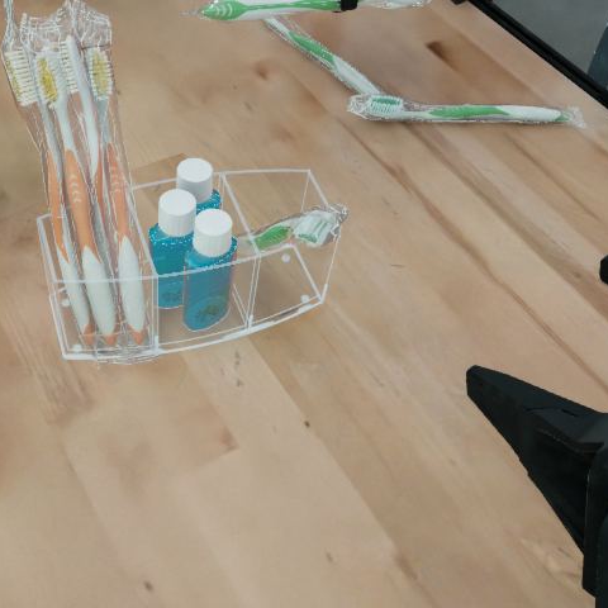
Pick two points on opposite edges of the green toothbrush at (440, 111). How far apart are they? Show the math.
Actual span ≈ 18.9 cm
Edges: (348, 105), (563, 120)
Span in pixels = sqrt((563 - 348)^2 + (120 - 105)^2) = 216 px
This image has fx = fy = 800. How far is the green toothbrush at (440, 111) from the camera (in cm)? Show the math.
Distance from the camera = focal length * actual span / span in pixels = 800 * 18.9 / 216 = 70.0 cm
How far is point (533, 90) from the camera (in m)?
0.724
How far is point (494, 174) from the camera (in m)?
0.650
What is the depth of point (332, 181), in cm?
63.3
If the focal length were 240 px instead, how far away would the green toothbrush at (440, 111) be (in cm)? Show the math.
Distance from the camera = focal length * actual span / span in pixels = 240 * 18.9 / 216 = 21.0 cm
